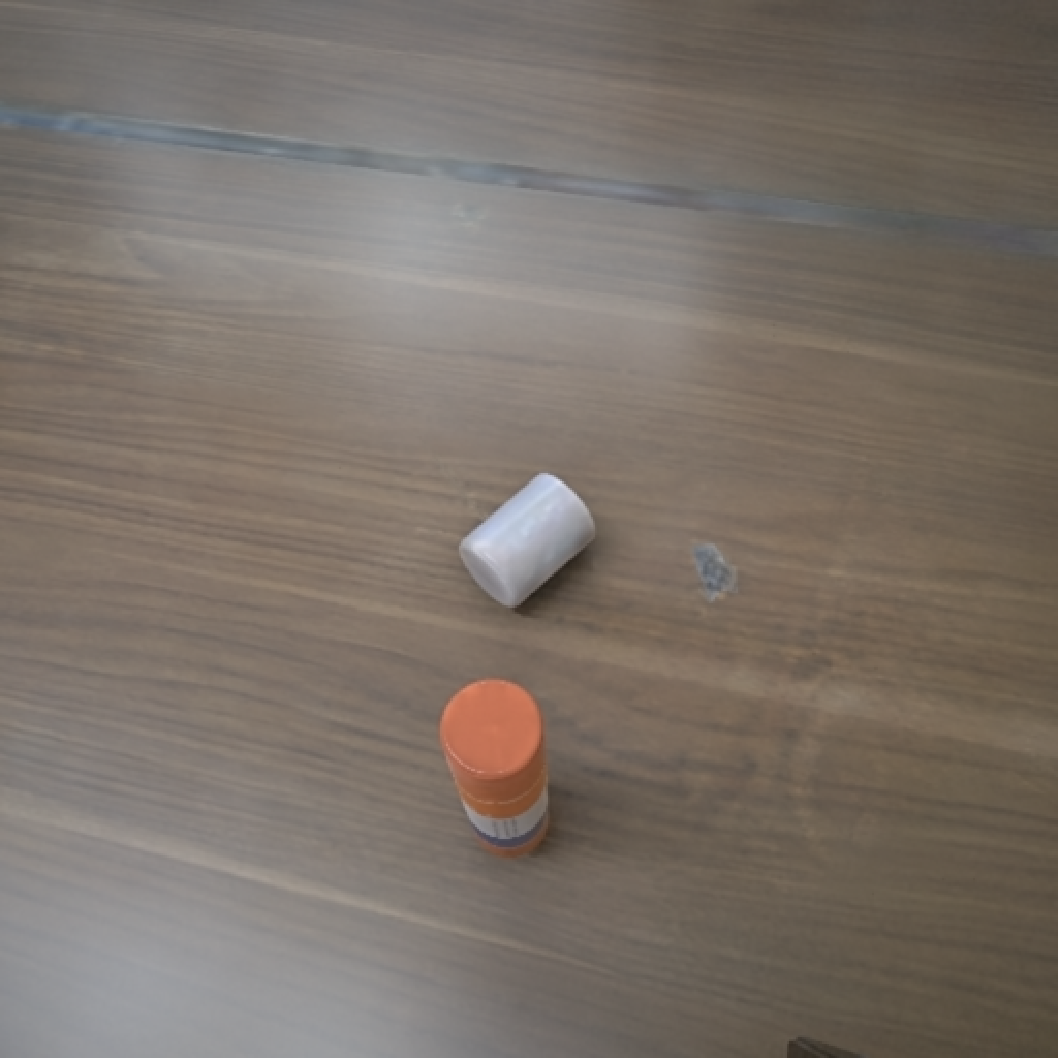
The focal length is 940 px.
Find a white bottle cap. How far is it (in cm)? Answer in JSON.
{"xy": [544, 532], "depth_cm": 35.4}
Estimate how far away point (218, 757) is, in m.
0.35
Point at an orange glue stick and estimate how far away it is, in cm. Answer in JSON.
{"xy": [523, 813], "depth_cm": 27.6}
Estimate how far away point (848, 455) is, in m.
0.41
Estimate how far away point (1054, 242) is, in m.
0.46
